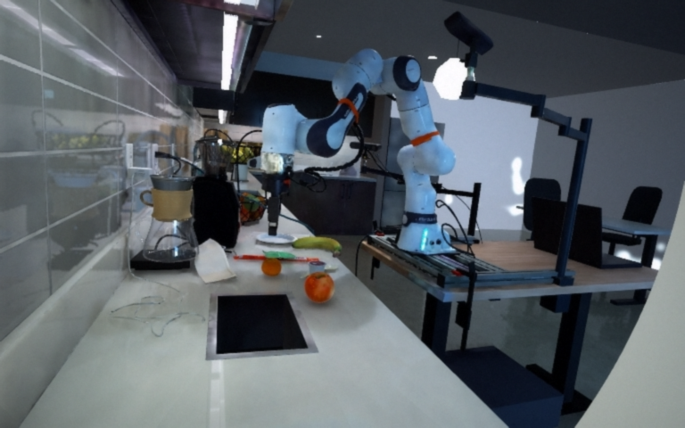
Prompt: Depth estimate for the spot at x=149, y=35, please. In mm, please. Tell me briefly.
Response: About 1163mm.

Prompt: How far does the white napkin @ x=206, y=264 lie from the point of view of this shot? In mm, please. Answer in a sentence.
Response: I'd estimate 1041mm.

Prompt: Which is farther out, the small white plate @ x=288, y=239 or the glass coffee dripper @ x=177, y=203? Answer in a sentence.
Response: The small white plate, it's more distant.

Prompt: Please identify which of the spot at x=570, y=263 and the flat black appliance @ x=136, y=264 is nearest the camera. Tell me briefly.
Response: The flat black appliance @ x=136, y=264, by the look of it.

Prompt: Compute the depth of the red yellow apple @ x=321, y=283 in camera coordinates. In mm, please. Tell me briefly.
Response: Roughly 867mm from the viewpoint.

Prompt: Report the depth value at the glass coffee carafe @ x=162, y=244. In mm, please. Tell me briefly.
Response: Approximately 992mm.

